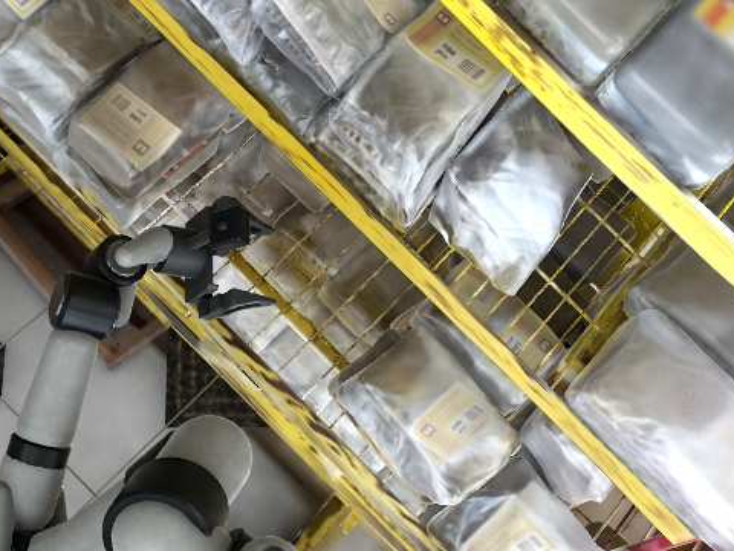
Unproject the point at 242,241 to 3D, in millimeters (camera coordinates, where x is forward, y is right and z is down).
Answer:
(1141, -135, -37)

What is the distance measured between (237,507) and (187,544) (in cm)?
129.4

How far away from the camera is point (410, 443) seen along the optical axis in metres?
1.216

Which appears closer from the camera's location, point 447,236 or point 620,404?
point 620,404

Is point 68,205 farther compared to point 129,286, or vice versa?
point 68,205

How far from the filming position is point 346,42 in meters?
1.034

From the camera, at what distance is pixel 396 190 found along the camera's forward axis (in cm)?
106.1

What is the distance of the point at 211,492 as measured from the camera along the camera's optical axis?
2.990 ft

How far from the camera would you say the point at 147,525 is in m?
0.862

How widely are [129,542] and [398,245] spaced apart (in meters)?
0.417

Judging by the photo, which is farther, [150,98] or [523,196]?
[150,98]

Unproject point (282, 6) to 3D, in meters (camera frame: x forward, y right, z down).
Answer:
(1.025, -0.083, -0.261)

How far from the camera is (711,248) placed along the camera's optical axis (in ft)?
3.093

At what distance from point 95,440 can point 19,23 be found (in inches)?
41.88

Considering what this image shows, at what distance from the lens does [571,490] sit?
128.6 centimetres

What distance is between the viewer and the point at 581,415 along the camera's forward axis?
107.8 cm

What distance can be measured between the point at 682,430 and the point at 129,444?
1.352 m

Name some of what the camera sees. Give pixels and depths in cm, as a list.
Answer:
- grey pack (701, 109): 88.0 cm
- clear pack (424, 386): 123.6 cm
